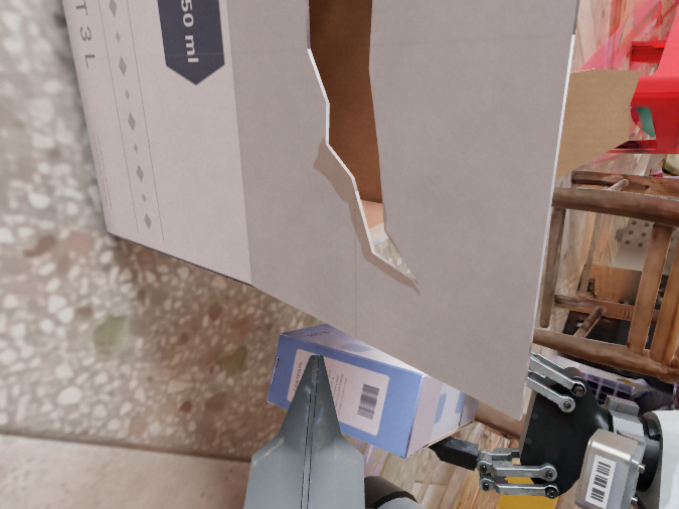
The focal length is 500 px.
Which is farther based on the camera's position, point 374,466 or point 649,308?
point 649,308

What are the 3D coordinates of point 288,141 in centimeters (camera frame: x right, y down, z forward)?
(-2.1, -4.7, 20.8)

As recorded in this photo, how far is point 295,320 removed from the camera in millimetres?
535

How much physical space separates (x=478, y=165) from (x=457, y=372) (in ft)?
0.236

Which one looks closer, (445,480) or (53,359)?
(53,359)

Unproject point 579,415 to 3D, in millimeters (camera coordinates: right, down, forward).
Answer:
(169, 114, 345)

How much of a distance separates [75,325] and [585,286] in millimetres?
1233

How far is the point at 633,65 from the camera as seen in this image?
146.8 cm

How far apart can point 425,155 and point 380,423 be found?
23.4 cm

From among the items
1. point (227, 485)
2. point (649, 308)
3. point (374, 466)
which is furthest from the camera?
point (649, 308)

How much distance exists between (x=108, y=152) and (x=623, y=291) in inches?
59.79

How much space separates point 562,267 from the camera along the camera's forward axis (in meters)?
1.344

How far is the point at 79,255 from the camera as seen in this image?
0.346m

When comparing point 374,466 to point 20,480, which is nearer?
point 20,480

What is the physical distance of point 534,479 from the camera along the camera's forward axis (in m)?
0.357

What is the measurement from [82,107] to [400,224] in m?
0.258

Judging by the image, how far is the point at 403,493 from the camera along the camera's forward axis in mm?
624

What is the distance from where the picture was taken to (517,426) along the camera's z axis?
2.798 ft

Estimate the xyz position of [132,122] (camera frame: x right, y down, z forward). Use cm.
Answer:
(-12.0, -7.6, 29.1)

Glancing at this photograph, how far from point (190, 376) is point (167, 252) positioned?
0.576ft

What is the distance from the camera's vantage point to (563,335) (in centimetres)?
110.3

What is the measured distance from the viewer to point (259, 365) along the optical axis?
50.7 centimetres

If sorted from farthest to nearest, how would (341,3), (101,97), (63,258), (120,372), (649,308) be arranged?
(649,308) > (120,372) > (341,3) > (63,258) > (101,97)
